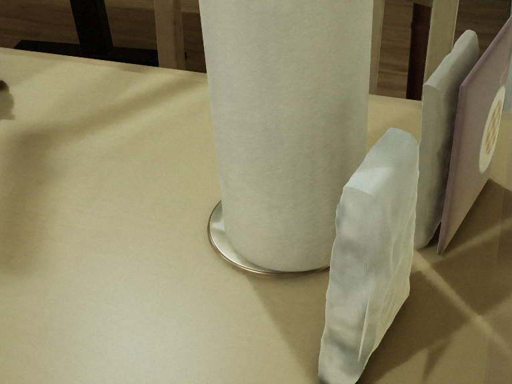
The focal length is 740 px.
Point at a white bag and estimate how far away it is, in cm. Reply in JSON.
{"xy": [392, 194], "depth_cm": 51.4}
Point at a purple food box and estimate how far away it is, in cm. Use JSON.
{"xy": [485, 110], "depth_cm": 66.7}
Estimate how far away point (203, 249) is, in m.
0.73
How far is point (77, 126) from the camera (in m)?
0.90
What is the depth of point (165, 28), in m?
1.17
